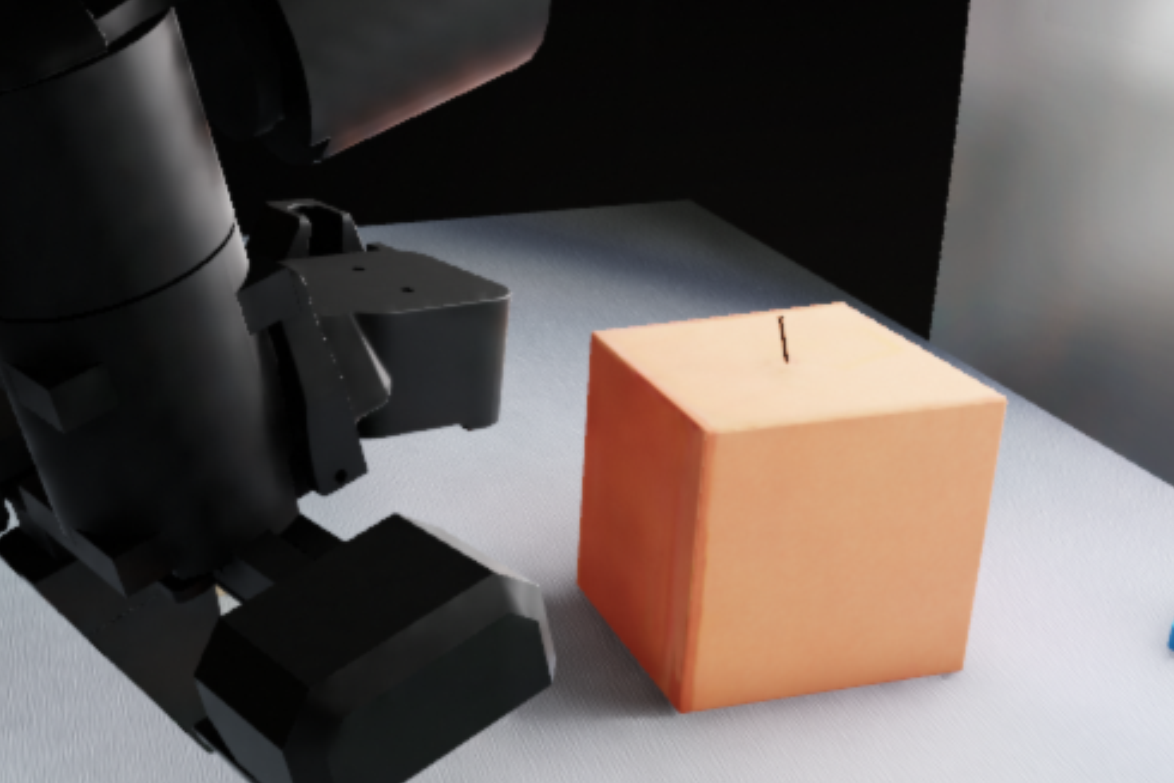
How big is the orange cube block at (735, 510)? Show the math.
Real size: about 13.9 cm
Opposite edges: (579, 529), (993, 480)
Size in the image = sqrt((993 - 579)^2 + (529 - 480)^2) = 417 px
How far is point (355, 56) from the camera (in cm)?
35.0
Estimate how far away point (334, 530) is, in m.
0.695
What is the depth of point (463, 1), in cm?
35.8
